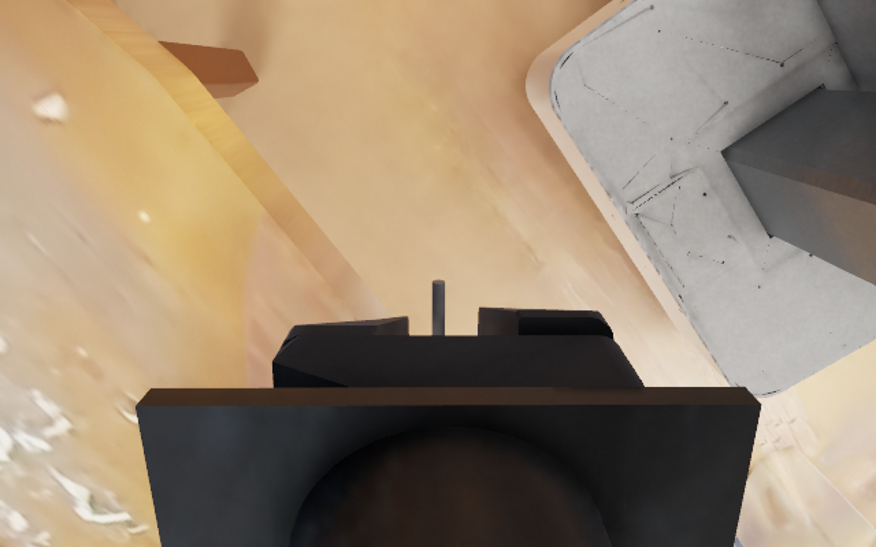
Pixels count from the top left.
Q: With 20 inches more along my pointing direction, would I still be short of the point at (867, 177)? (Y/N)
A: N
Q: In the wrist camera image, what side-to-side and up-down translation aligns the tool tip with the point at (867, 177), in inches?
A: 12.5 inches to the right, then 0.2 inches up
